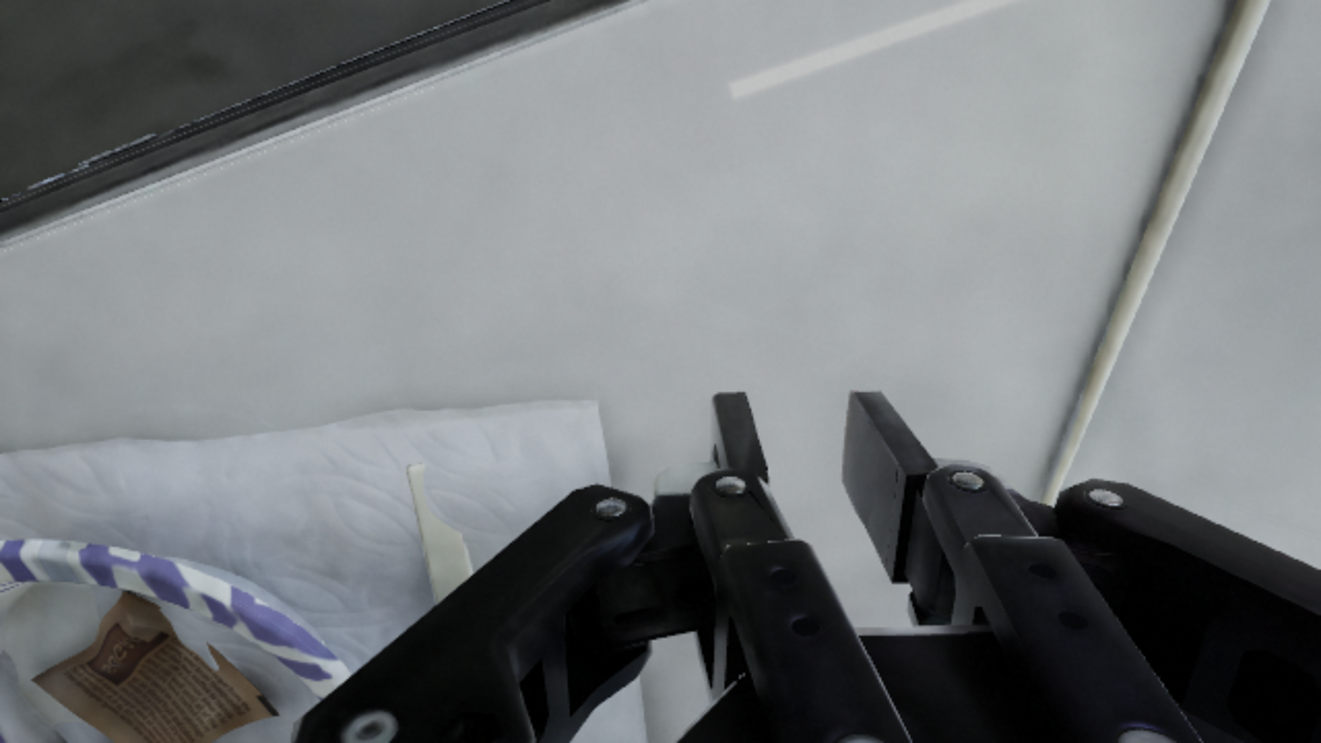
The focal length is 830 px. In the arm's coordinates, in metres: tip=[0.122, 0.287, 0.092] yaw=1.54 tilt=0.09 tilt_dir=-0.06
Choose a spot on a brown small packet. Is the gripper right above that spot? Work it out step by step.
Brown small packet: at (141, 667)
Where the gripper would land: (758, 340)
Offset right in the image ~ -0.182 m
Offset up in the image ~ -0.103 m
Image right, in the arm's axes = (cos(yaw), sin(yaw)) = (cos(1.54), sin(1.54)) = (0.031, 1.000)
Image up, in the arm's axes = (-sin(yaw), cos(yaw)) = (-1.000, 0.031)
Move = offset right * image right + offset up * image up = -0.182 * (0.031, 1.000) + (-0.103) * (-1.000, 0.031) = (0.097, -0.185) m
Target = tip + move = (0.122, 0.287) + (0.097, -0.185) = (0.219, 0.102) m
Distance to move = sqrt(0.097**2 + (-0.185)**2) = 0.209 m
Lined up (within 0.02 m)? 0.209 >= 0.02, so no
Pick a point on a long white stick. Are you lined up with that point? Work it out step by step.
Long white stick: at (1225, 77)
Where the gripper would land: (758, 340)
Offset right in the image ~ 0.100 m
Offset up in the image ~ 0.067 m
Image right, in the arm's axes = (cos(yaw), sin(yaw)) = (cos(1.54), sin(1.54)) = (0.031, 1.000)
Image up, in the arm's axes = (-sin(yaw), cos(yaw)) = (-1.000, 0.031)
Move = offset right * image right + offset up * image up = 0.100 * (0.031, 1.000) + 0.067 * (-1.000, 0.031) = (-0.064, 0.102) m
Target = tip + move = (0.122, 0.287) + (-0.064, 0.102) = (0.058, 0.389) m
Distance to move = sqrt((-0.064)**2 + 0.102**2) = 0.120 m
Lined up (within 0.02 m)? 0.120 >= 0.02, so no
